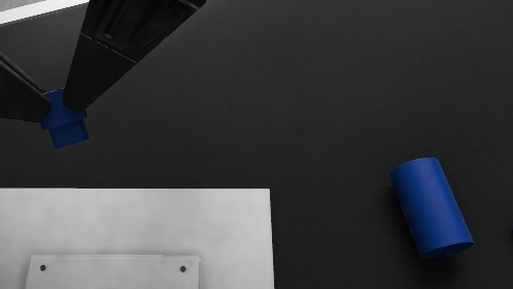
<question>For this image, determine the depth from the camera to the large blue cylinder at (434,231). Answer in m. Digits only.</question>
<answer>0.338</answer>
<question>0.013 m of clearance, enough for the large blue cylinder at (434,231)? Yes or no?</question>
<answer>No.</answer>
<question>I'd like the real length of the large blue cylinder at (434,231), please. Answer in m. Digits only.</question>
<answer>0.062</answer>
